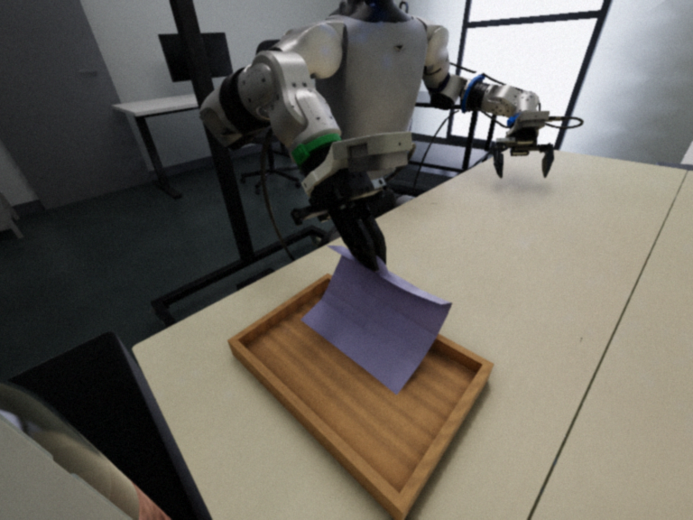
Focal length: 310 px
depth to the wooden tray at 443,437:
253 mm
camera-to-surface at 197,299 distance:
1603 mm
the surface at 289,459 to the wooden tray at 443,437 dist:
131 mm
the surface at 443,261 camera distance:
495 mm
